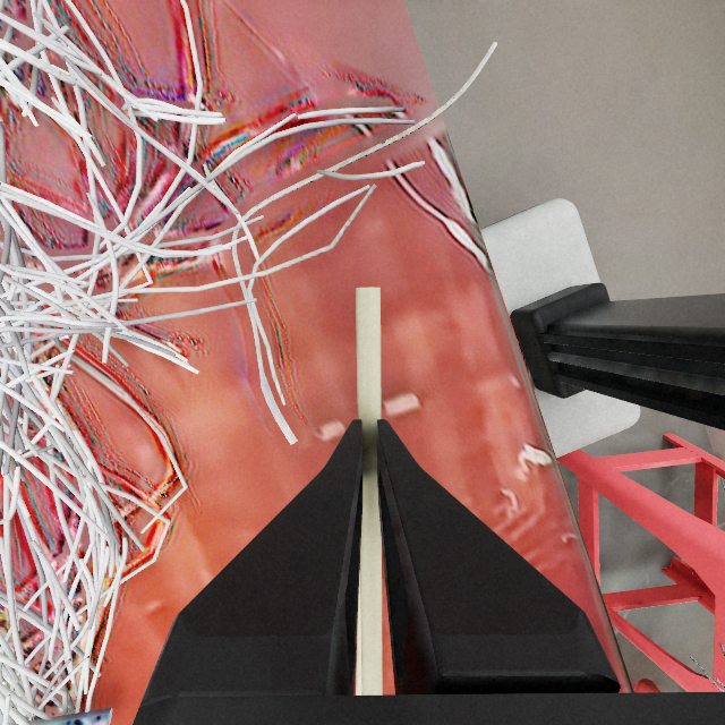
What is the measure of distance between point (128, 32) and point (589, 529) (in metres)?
1.036

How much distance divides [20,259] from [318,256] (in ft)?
0.419

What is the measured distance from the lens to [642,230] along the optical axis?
0.821m

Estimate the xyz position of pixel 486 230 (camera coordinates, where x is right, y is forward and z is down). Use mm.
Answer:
(225, 637, -239)

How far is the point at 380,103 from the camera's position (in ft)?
0.521

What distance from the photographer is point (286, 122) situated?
156 millimetres

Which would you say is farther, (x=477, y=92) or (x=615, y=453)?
(x=615, y=453)

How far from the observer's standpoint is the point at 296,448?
0.582 ft

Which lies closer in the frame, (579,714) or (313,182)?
(579,714)

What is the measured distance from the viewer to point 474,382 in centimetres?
17.7

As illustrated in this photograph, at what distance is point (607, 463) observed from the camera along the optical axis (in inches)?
30.90

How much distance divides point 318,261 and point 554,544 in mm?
193

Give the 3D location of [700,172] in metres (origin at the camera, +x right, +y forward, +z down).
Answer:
(0.780, 0.811, -0.438)

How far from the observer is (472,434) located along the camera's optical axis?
0.590 ft

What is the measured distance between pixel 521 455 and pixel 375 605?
0.105m

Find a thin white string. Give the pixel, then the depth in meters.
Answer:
(470, 80), 0.158 meters

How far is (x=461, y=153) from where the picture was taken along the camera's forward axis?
2.565 ft

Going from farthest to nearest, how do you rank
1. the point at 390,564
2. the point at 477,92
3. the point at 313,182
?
the point at 477,92 > the point at 313,182 > the point at 390,564
